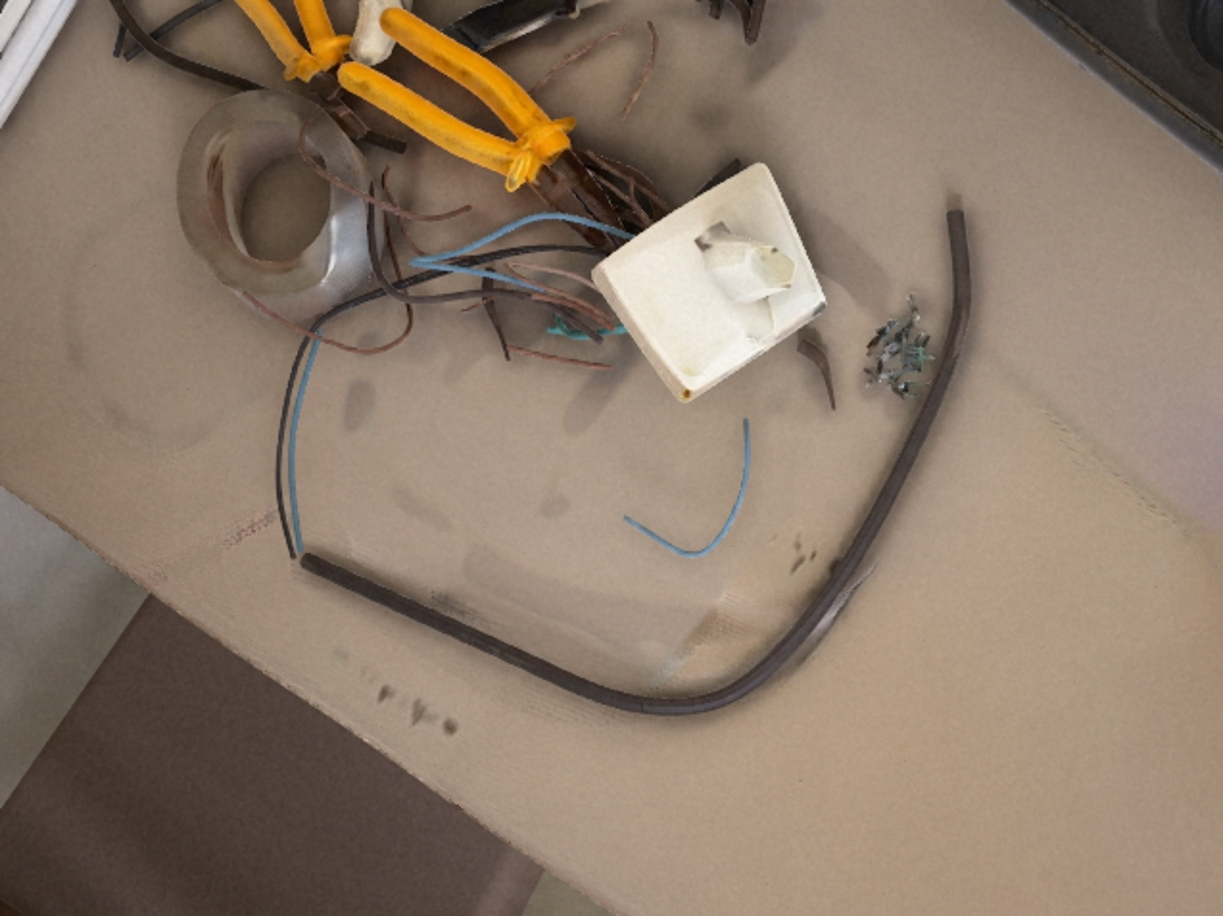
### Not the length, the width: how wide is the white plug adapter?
3 centimeters

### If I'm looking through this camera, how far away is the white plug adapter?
177 centimeters

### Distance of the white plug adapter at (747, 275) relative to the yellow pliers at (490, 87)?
21 centimeters

